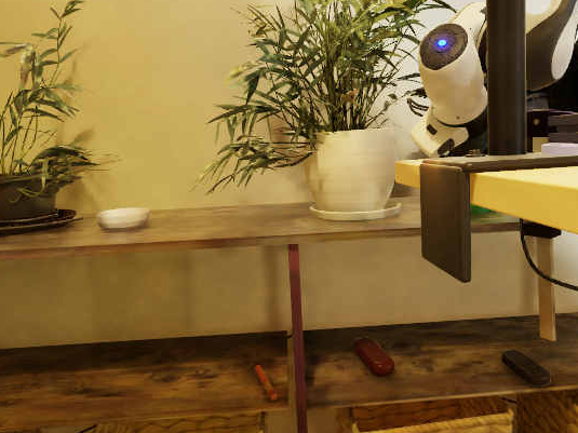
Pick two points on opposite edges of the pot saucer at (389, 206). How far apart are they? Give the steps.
Actual size ≈ 16.1 cm
Edges: (312, 214), (399, 210)
Apparent size = √((399 - 312)² + (214 - 210)²) = 87 px
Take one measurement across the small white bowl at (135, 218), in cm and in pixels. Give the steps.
Actual size ≈ 8.7 cm
Edges: (96, 219), (147, 219)
Apparent size = 147 - 96 = 51 px
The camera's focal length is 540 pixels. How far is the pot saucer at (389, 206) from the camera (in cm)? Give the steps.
Distance = focal length · actual size / apparent size = 540 · 16.1 / 87 = 99.9 cm
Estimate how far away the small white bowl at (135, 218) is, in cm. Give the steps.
Distance = focal length · actual size / apparent size = 540 · 8.7 / 51 = 92.1 cm
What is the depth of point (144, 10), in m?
1.171
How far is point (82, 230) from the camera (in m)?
0.986
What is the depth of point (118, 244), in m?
0.857
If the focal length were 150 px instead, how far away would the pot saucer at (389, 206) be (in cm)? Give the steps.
Distance = focal length · actual size / apparent size = 150 · 16.1 / 87 = 27.8 cm
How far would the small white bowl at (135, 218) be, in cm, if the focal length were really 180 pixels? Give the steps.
Distance = focal length · actual size / apparent size = 180 · 8.7 / 51 = 30.7 cm
